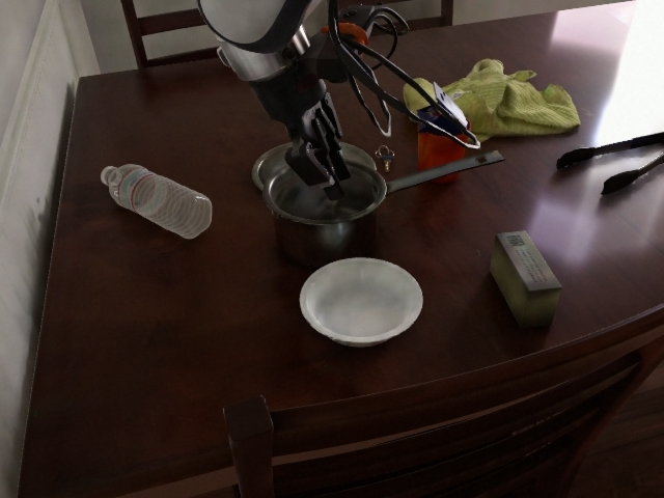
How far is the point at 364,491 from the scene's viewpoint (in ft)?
1.854

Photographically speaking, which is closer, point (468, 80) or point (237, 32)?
point (237, 32)

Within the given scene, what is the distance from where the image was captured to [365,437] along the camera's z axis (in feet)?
1.391

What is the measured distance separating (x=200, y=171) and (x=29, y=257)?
0.974 ft

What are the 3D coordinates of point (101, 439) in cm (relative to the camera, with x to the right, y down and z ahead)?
(-22.0, 18.1, 57.4)

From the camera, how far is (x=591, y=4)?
2.160 metres

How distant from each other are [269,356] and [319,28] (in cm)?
154.0

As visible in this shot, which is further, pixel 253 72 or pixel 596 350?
pixel 253 72

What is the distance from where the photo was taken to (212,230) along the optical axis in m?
0.830

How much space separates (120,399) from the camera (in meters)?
0.609

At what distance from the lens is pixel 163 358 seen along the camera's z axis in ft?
2.136

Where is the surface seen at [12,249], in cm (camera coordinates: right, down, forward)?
(-36.7, 0.1, 69.4)

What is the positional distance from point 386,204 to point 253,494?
0.495m

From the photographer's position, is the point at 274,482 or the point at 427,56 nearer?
the point at 274,482

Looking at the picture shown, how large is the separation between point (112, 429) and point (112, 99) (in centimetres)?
78.9

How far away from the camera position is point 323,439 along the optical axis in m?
0.405

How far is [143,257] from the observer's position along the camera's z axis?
788 millimetres
